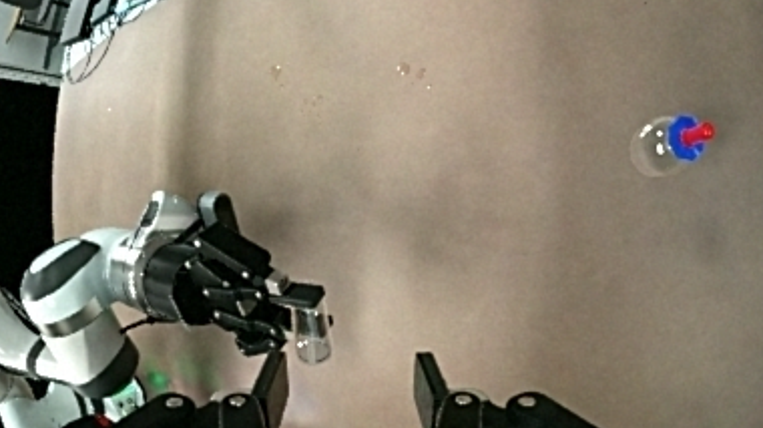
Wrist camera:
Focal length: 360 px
Q: Work out how much the end effector should move sideways and vertically to point at the point at (679, 67). (Unit: centimeters)
A: Right: 36.8 centimetres, up: 21.1 centimetres.
Q: The clear bottle left of the gripper? Write 1 for yes and 0 for no.
A: 0
Q: In the gripper frame, how far must I translate up or down so I'm aligned with the clear bottle? (Unit: centimeters)
A: Up: 11.5 centimetres.
Q: Teleop check — nudging the hand 4 centimetres forward, would it still be short of the clear bottle? Write 1 for yes and 0 for no.
A: 1
